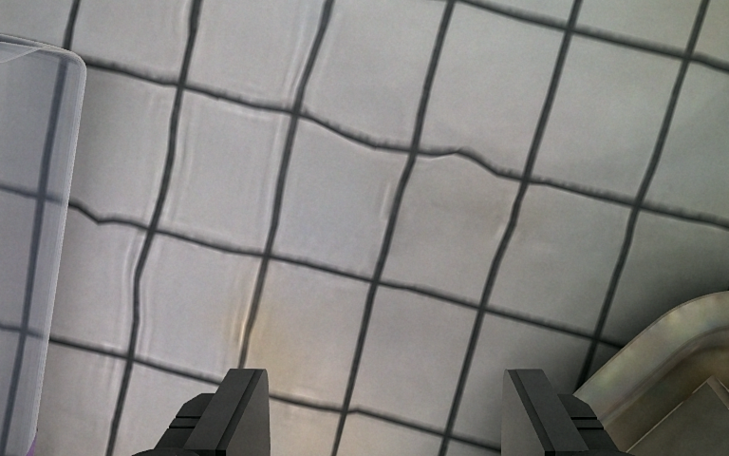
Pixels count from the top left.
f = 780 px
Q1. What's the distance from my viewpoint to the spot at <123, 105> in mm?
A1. Roughly 255 millimeters

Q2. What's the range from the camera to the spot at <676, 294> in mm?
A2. Roughly 262 millimeters

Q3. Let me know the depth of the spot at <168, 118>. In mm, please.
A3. Roughly 255 millimeters

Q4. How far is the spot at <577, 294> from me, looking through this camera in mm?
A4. Roughly 263 millimeters

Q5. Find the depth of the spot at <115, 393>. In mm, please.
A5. Roughly 274 millimeters

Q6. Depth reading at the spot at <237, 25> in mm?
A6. Roughly 249 millimeters

